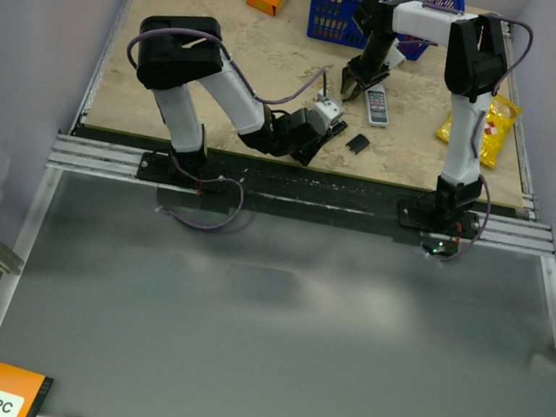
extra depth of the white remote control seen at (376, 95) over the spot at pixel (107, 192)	9 in
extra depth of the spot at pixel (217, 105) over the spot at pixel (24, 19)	13 in
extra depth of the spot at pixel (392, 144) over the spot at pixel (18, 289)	11 in
